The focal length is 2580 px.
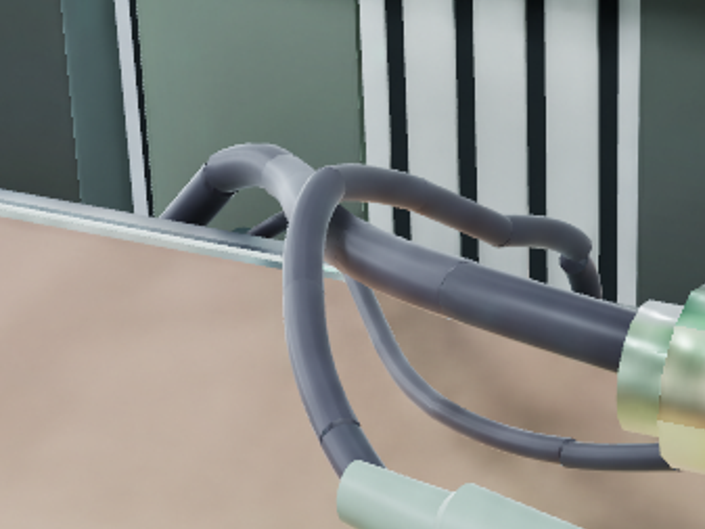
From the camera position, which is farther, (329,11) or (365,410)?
(329,11)

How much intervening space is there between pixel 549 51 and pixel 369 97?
0.113m

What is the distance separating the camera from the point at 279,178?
18.59 inches

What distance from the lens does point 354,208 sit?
1451 mm

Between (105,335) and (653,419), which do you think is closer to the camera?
(653,419)

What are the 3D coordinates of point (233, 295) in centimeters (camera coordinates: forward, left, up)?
(49.0, 2.3, -0.6)

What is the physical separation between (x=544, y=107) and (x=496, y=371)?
0.916 metres

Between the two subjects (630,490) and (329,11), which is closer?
(630,490)

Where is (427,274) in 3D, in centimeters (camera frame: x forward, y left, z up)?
(36.1, -1.1, -0.1)

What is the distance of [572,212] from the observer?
138.6cm

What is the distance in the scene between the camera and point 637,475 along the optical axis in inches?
16.82

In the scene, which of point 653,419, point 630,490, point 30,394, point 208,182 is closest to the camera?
point 653,419

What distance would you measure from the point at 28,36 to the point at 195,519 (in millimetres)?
1061

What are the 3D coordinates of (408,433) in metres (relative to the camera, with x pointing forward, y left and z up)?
(0.442, -0.010, -0.029)

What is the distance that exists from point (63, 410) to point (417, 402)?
0.075 m

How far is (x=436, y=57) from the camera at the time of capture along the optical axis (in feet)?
4.527

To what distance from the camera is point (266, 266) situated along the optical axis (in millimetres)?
516

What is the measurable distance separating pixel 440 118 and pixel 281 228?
875 mm

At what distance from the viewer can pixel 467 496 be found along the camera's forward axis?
11.67 inches

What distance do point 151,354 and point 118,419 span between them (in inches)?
0.92

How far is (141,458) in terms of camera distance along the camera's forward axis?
43.8cm

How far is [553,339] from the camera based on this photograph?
1.120 ft

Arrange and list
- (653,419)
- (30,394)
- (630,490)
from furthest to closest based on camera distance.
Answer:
(30,394), (630,490), (653,419)
